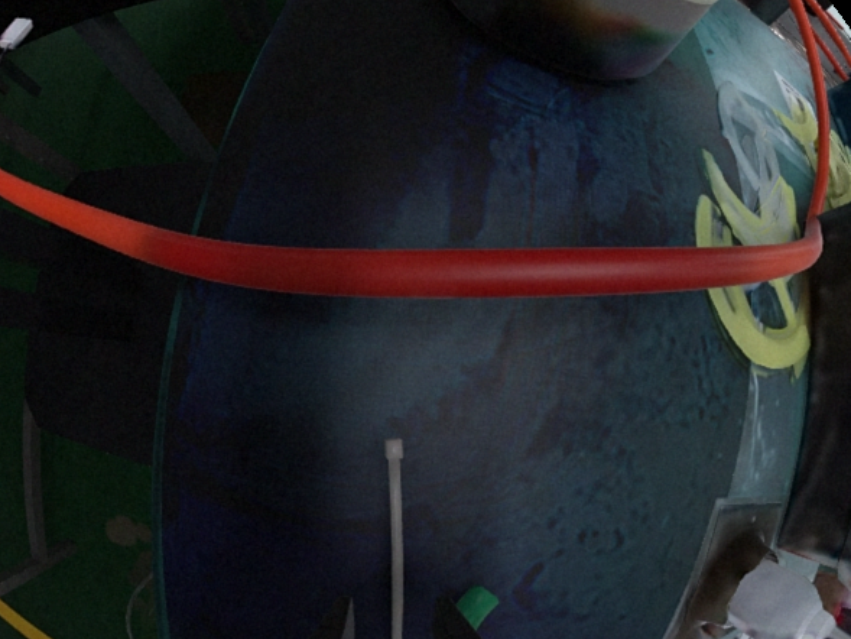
Is the separation between the brownish-grey square slab seen at 747,529 and the tool tip below 30 centimetres? Answer yes or no. Yes.
In the wrist view, how should the gripper be shifted to sit in line with the white cable tie seen at 395,512, in cm? 0.1 centimetres right / 1.1 centimetres up.
Which way should you move, and how far in each direction, so you point directly at the yellow curved strip seen at 754,343, in cm? 15.4 centimetres right / 6.1 centimetres up.
How far in front of the tool tip does the white cable tie seen at 395,512 sit along the gripper's pointing direction, ignoring sideways offset, in cm? ~3.1 centimetres.
Please report the left/right offset of the spot at pixel 208,539 from the gripper. [cm] 6.3 centimetres left.
How far the fingers are from the spot at pixel 325,275, in cm? ~8.3 centimetres.
Where is the spot at pixel 578,414 left-right relative to the gripper fingers, and how far, in cm? 6.1 centimetres right.
